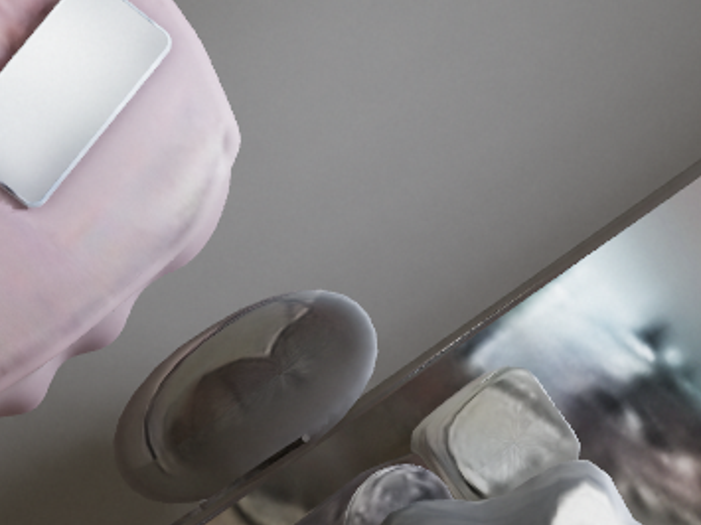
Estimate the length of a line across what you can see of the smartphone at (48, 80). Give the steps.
Actual span ~ 7.9 cm
Edges: (16, 54), (105, 128)
Span in pixels = sqrt((105 - 16)**2 + (128 - 54)**2) = 116 px
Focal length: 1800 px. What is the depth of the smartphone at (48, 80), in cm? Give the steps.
Distance from the camera = focal length * actual span / span in pixels = 1800 * 7.9 / 116 = 122.6 cm
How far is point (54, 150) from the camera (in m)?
1.239
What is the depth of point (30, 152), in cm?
123.6
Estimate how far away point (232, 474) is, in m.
1.268
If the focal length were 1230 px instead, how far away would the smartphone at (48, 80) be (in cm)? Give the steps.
Distance from the camera = focal length * actual span / span in pixels = 1230 * 7.9 / 116 = 83.8 cm
